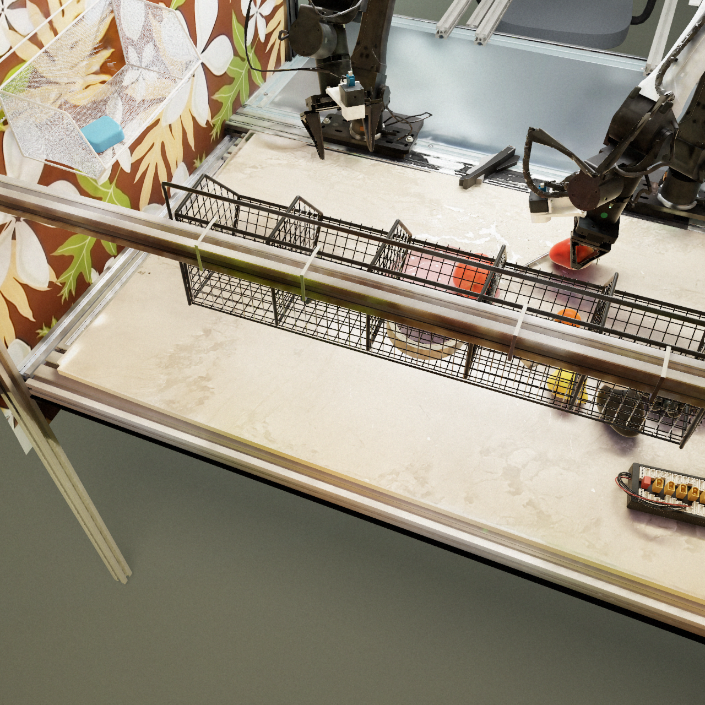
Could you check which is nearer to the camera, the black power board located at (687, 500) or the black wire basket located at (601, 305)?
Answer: The black wire basket.
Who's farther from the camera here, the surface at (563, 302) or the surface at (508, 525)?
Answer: The surface at (563, 302).
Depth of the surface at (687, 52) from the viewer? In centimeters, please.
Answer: 103.1 centimeters.
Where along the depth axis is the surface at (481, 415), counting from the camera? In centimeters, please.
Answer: 107.5 centimeters.
